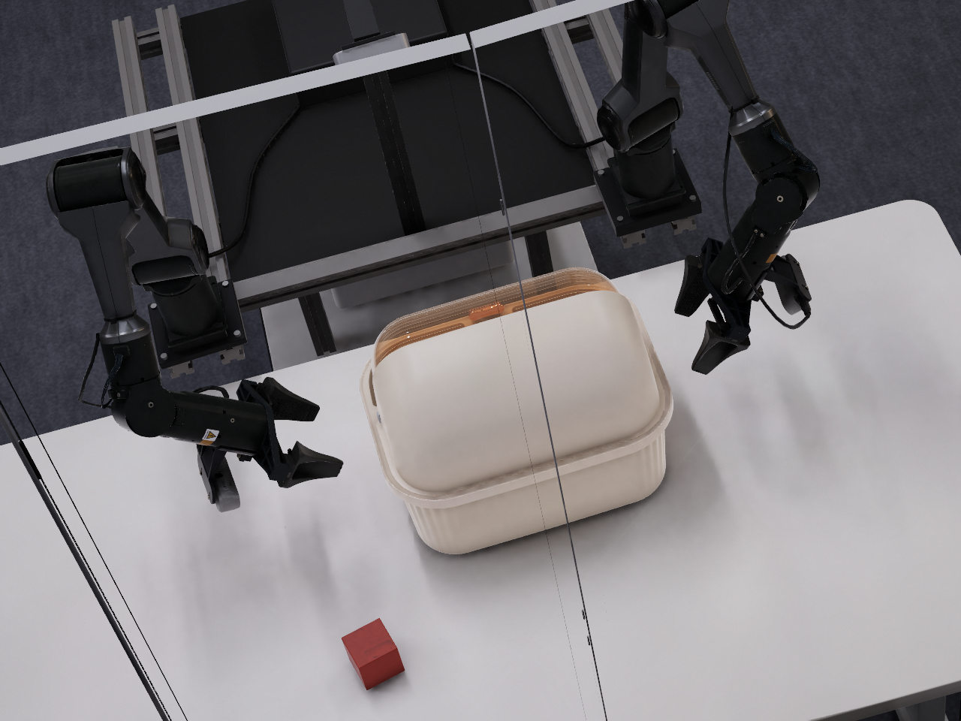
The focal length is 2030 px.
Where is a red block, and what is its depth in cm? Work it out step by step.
Pixel: (364, 647)
Opposite edges: (359, 628), (386, 679)
Span in the image = √((386 - 359)² + (679 - 628)²) = 58 px
True span ≈ 6.7 cm
Depth = focal length · true span / span in the image = 2030 · 6.7 / 58 = 234.5 cm
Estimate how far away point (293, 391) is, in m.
2.617
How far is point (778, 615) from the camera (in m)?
2.293
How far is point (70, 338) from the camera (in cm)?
377.9
